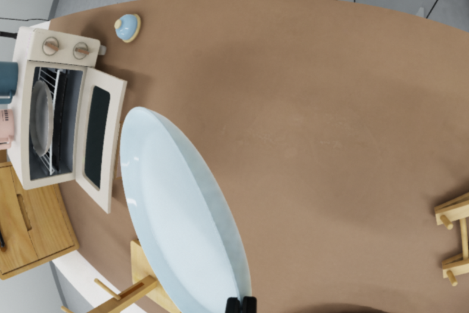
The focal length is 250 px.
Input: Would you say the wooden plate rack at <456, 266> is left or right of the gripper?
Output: Right.
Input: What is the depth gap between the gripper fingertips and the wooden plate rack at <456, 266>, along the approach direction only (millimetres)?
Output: 125 mm.
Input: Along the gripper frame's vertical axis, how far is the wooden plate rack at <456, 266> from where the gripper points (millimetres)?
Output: Down 120 mm.
